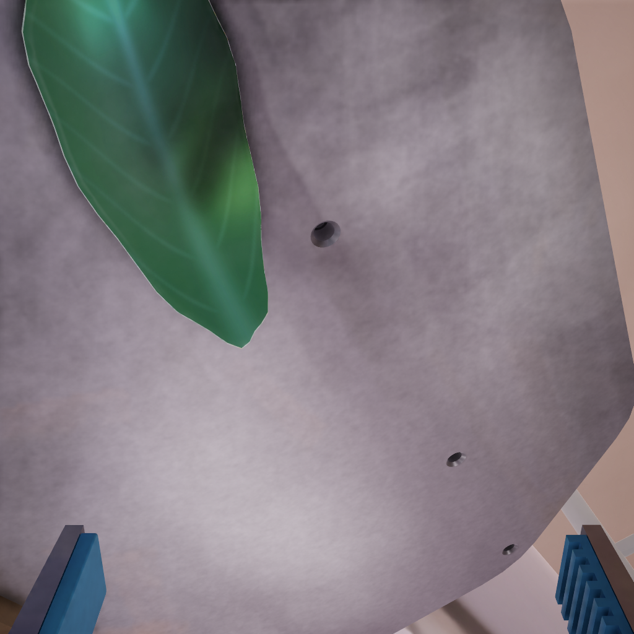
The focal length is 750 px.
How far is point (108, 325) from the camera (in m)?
0.295
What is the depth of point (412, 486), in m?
0.440
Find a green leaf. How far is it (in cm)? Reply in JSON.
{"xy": [132, 122], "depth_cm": 23.8}
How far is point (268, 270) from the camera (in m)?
0.303
